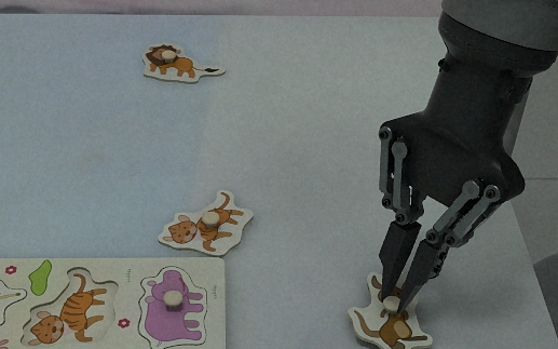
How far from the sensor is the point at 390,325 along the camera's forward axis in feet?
1.938

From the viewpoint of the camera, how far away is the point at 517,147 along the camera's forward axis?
1936 millimetres

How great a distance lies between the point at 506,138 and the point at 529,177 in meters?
0.817

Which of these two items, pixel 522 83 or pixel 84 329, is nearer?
pixel 522 83

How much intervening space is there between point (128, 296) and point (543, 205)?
135.1cm

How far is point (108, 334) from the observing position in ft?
1.902

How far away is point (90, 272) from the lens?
2.032 feet

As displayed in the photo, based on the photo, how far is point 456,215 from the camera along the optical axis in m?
0.541

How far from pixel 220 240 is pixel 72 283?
0.109m

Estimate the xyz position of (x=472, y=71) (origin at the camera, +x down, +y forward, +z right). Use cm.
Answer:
(-5.8, 50.6, 10.9)

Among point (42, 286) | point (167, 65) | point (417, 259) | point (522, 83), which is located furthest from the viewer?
point (167, 65)

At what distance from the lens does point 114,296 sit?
604 millimetres

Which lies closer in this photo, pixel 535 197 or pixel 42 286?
pixel 42 286

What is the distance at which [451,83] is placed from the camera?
516 millimetres

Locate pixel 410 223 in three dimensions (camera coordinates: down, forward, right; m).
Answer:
(0.031, 0.573, 0.084)

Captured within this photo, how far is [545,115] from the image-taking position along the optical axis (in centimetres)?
202.8

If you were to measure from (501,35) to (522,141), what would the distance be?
1.529 meters
